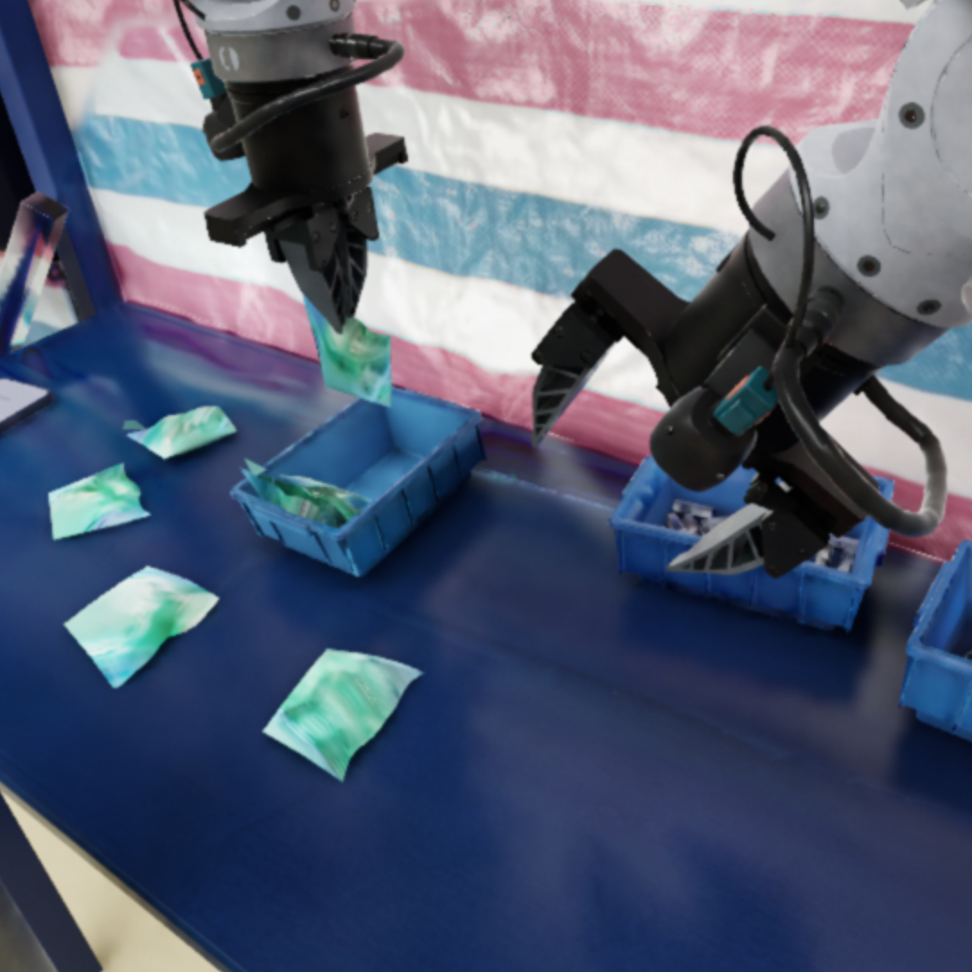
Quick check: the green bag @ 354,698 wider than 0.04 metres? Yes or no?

Yes.

